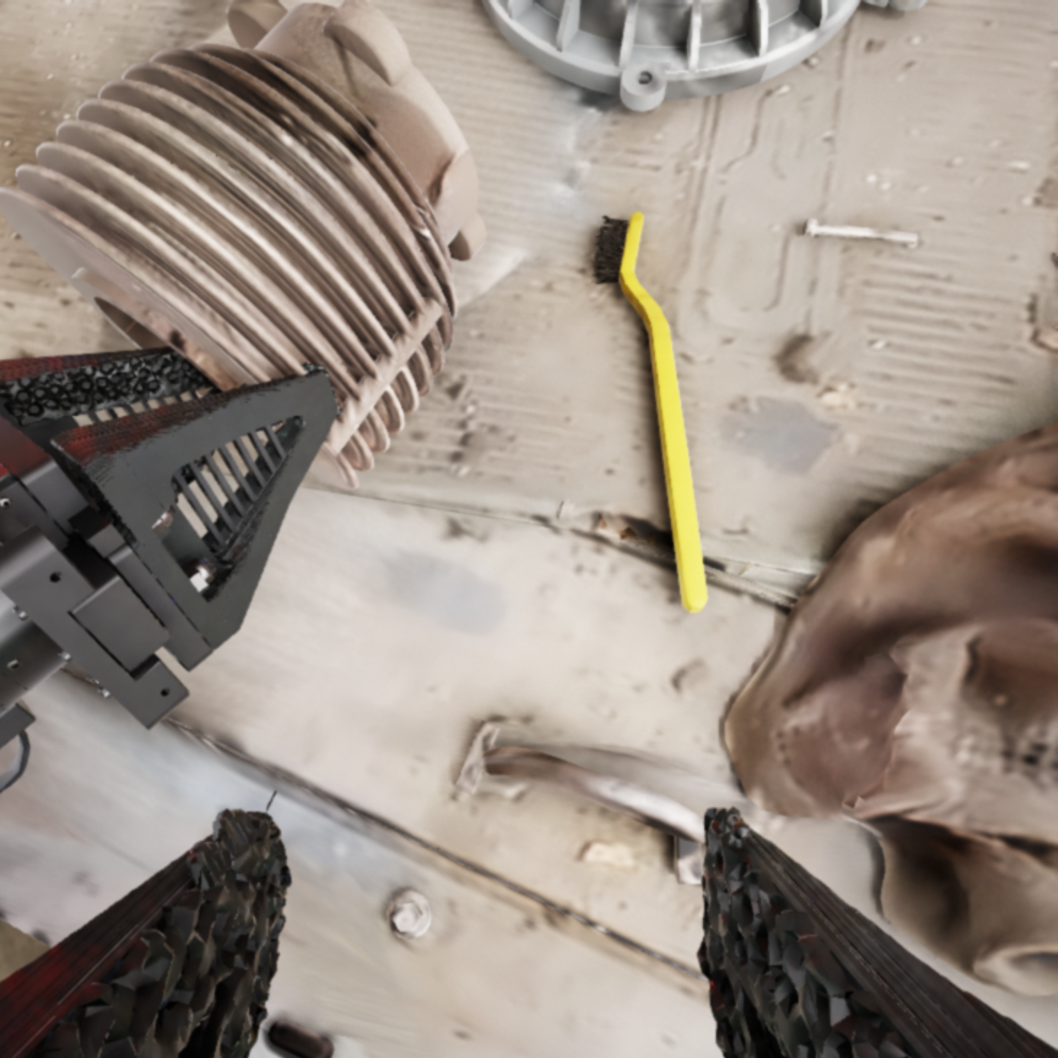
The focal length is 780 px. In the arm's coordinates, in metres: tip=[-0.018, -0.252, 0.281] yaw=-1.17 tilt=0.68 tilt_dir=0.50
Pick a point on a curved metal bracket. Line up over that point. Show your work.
Curved metal bracket: at (687, 867)
Spot straight below the gripper: (540, 800)
Offset right in the image ≈ 0.050 m
Offset up in the image ≈ -0.021 m
Image right, in the arm's axes = (cos(yaw), sin(yaw)) = (cos(-1.17), sin(-1.17)) = (0.390, -0.921)
Image up, in the arm's axes = (-sin(yaw), cos(yaw)) = (0.921, 0.390)
Move = offset right × image right + offset up × image up = 0.050 × (0.390, -0.921) + (-0.021) × (0.921, 0.390) = (0.000, -0.054) m
Goal = tip + move = (-0.018, -0.252) + (0.000, -0.054) = (-0.018, -0.306) m
Distance to move = √(0.000² + (-0.054)²) = 0.054 m
Lined up already (within 0.02 m)? 0.054 ≥ 0.02, so no
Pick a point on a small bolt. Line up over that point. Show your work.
Small bolt: at (412, 922)
Spot straight below the gripper: (540, 800)
Offset right in the image ≈ -0.043 m
Offset up in the image ≈ -0.040 m
Image right, in the arm's axes = (cos(yaw), sin(yaw)) = (cos(-1.17), sin(-1.17)) = (0.390, -0.921)
Image up, in the arm's axes = (-sin(yaw), cos(yaw)) = (0.921, 0.390)
Move = offset right × image right + offset up × image up = -0.043 × (0.390, -0.921) + (-0.040) × (0.921, 0.390) = (-0.054, 0.024) m
Goal = tip + move = (-0.018, -0.252) + (-0.054, 0.024) = (-0.072, -0.228) m
Distance to move = √((-0.054)² + 0.024²) = 0.059 m
Lined up already (within 0.02 m)? 0.059 ≥ 0.02, so no
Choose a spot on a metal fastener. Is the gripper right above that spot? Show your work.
Metal fastener: at (899, 238)
Spot straight below the gripper: (540, 800)
Offset right in the image ≈ 0.148 m
Offset up in the image ≈ 0.222 m
Image right, in the arm's axes = (cos(yaw), sin(yaw)) = (cos(-1.17), sin(-1.17)) = (0.390, -0.921)
Image up, in the arm's axes = (-sin(yaw), cos(yaw)) = (0.921, 0.390)
Move = offset right × image right + offset up × image up = 0.148 × (0.390, -0.921) + 0.222 × (0.921, 0.390) = (0.262, -0.050) m
Goal = tip + move = (-0.018, -0.252) + (0.262, -0.050) = (0.244, -0.302) m
Distance to move = √(0.262² + (-0.050)²) = 0.267 m
Lined up (within 0.02 m)? 0.267 ≥ 0.02, so no
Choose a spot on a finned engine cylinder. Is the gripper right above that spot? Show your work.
Finned engine cylinder: at (206, 219)
Spot straight below the gripper: (540, 800)
Offset right in the image ≈ -0.088 m
Offset up in the image ≈ 0.156 m
Image right, in the arm's axes = (cos(yaw), sin(yaw)) = (cos(-1.17), sin(-1.17)) = (0.390, -0.921)
Image up, in the arm's axes = (-sin(yaw), cos(yaw)) = (0.921, 0.390)
Move = offset right × image right + offset up × image up = -0.088 × (0.390, -0.921) + 0.156 × (0.921, 0.390) = (0.109, 0.142) m
Goal = tip + move = (-0.018, -0.252) + (0.109, 0.142) = (0.091, -0.110) m
Distance to move = √(0.109² + 0.142²) = 0.179 m
Lined up (within 0.02 m)? 0.179 ≥ 0.02, so no
